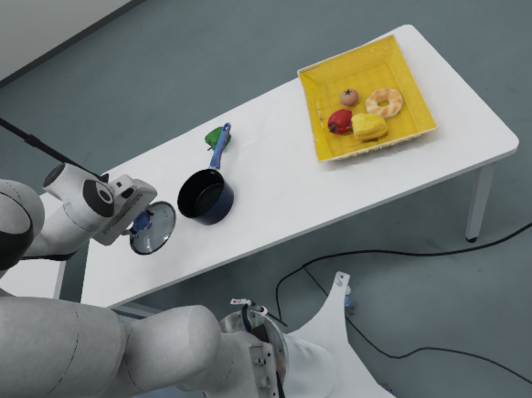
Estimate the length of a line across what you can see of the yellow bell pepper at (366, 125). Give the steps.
Physical span ≈ 8.9 cm
Edges: (353, 128), (384, 122)
Span in pixels = √((384 − 353)² + (128 − 122)²) = 32 px
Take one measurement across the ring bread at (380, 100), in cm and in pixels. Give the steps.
Physical span ≈ 10.4 cm
Edges: (368, 97), (401, 107)
Span in pixels = √((401 − 368)² + (107 − 97)²) = 34 px
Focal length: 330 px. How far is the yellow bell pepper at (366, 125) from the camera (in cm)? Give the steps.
Depth = focal length × physical span ÷ span in pixels = 330 × 8.9 ÷ 32 = 91.8 cm
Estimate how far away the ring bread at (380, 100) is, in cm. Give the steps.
Depth = focal length × physical span ÷ span in pixels = 330 × 10.4 ÷ 34 = 100.9 cm
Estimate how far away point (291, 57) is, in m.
2.550
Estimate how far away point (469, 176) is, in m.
1.553
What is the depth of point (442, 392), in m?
1.198
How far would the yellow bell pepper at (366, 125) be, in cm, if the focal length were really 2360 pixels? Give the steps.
Depth = focal length × physical span ÷ span in pixels = 2360 × 8.9 ÷ 32 = 656.4 cm
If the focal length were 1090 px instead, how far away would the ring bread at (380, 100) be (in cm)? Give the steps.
Depth = focal length × physical span ÷ span in pixels = 1090 × 10.4 ÷ 34 = 333.4 cm
